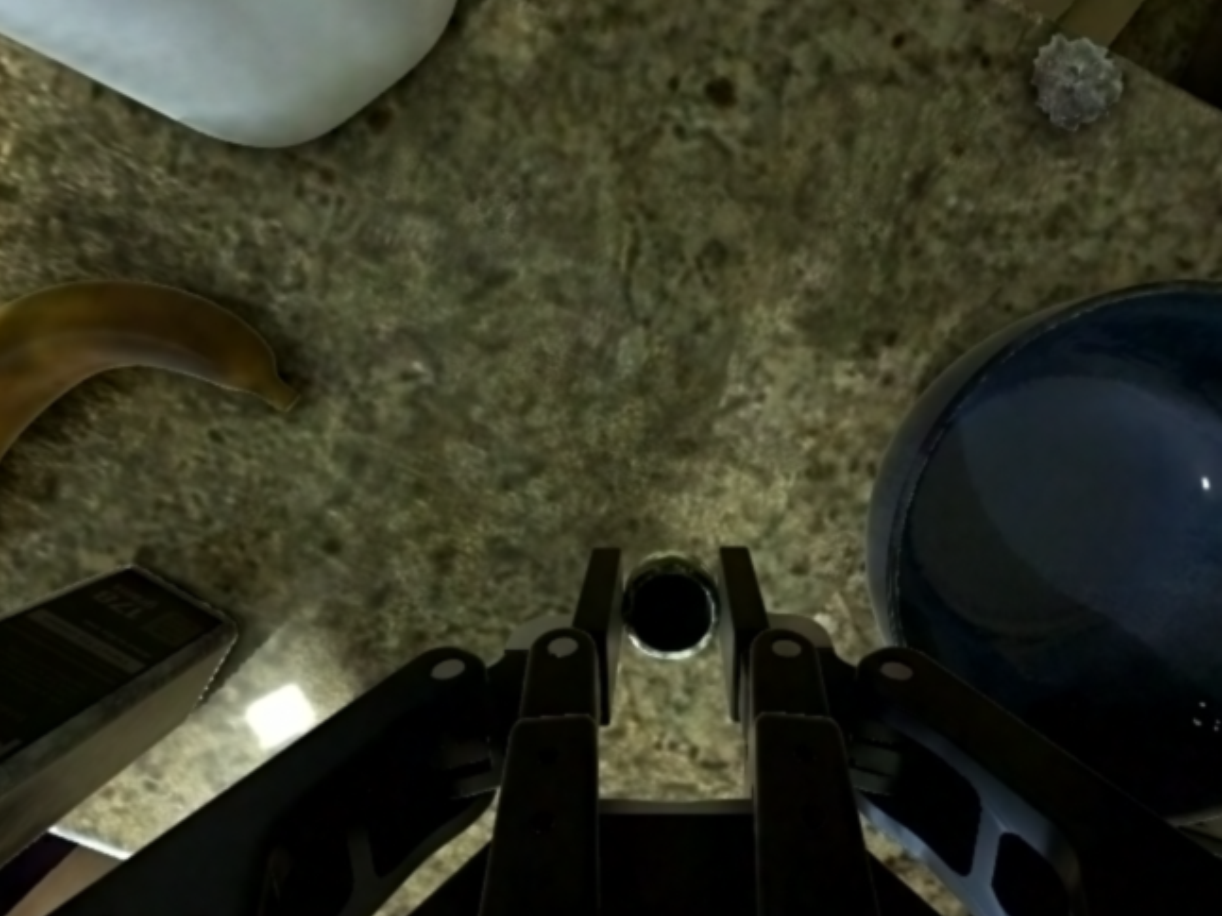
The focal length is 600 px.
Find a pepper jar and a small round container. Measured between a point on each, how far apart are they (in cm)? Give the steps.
Pepper jar: at (12, 752), depth ≈ 16.5 cm
Small round container: at (688, 610), depth ≈ 15.1 cm
Difference in the image plane ≈ 19.0 cm
Depth difference = 16.5 − 15.1 = 1.4 cm
Distance = √(difference in the image plane² + depth difference²) = √(19.0² + 1.4²) = 19.1 cm
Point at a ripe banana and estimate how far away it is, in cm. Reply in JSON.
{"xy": [6, 376], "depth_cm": 21.2}
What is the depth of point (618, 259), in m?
0.242
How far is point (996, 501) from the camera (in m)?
0.254
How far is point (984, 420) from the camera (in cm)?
24.7
